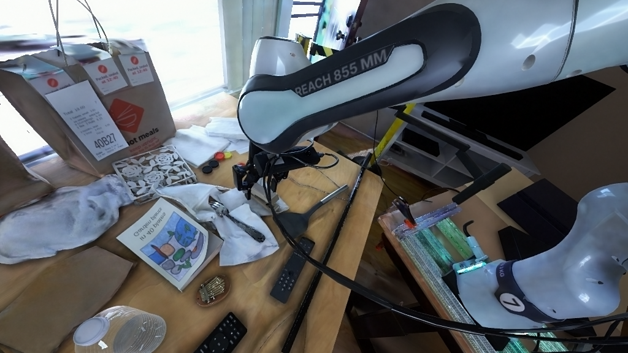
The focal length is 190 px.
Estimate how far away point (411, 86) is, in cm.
15.9
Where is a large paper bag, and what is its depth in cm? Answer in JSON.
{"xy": [123, 114], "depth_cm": 52.8}
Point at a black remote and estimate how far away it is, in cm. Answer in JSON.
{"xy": [229, 330], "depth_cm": 39.1}
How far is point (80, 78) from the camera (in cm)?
42.1
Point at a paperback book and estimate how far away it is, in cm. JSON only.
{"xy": [175, 245], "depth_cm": 45.5}
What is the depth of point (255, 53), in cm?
30.0
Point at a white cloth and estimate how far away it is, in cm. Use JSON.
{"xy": [102, 200], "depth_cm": 47.7}
